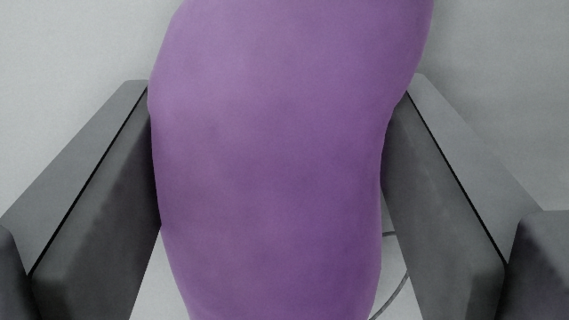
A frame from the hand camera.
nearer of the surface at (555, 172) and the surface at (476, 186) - The surface at (476, 186).
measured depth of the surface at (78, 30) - 4 inches.
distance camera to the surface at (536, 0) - 4 inches.
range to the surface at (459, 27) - 4 inches.
